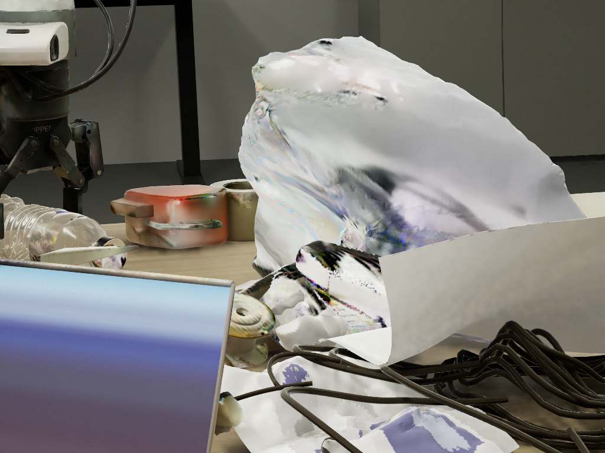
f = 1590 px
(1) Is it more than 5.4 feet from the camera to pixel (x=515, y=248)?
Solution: no
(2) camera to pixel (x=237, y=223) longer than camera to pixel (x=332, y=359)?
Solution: yes
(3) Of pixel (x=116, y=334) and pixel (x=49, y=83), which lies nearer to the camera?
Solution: pixel (x=116, y=334)
